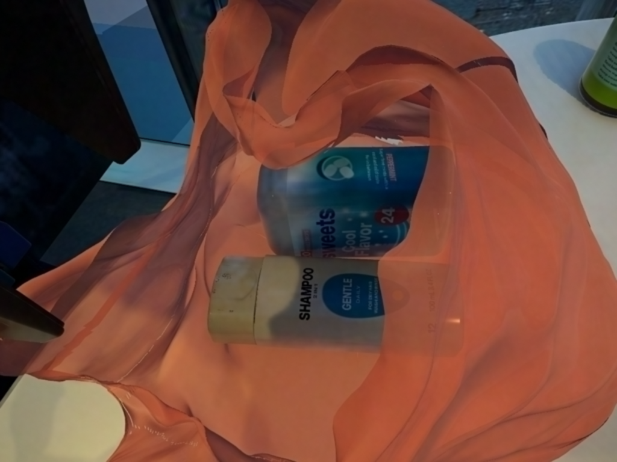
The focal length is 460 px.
> Say the depth of point 379,172. (Unit: cm)
21.4
> Taking 50cm as the threshold, is point 266,217 beyond it from the camera? (Y/N)
N
> Along the optical axis, what's the offset from point 560,154 to point 194,49? (Unit: cm)
85.0
